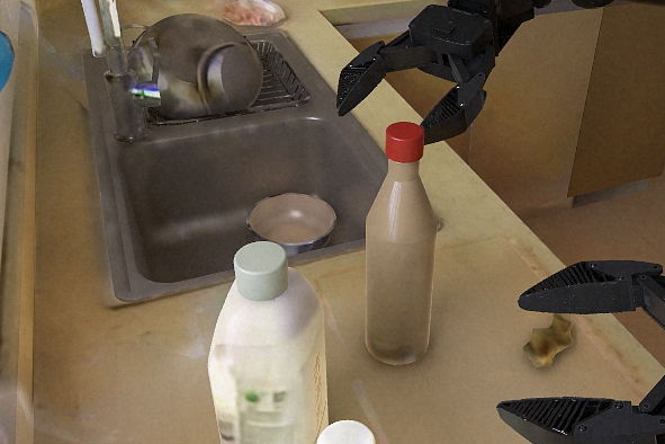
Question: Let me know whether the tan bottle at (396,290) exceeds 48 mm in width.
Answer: yes

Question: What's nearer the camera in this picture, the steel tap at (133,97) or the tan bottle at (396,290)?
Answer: That's the tan bottle.

